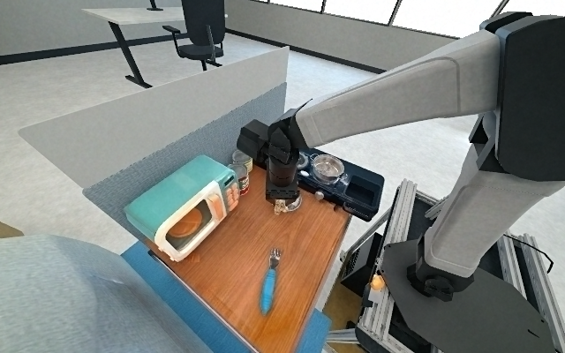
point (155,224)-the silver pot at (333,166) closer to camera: Point (155,224)
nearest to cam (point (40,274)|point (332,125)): Point (332,125)
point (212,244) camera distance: 17.7 inches
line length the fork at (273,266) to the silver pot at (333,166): 14.3 inches
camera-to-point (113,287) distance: 14.7 inches
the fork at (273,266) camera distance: 16.7 inches
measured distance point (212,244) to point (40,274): 11.1 inches
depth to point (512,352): 11.8 inches
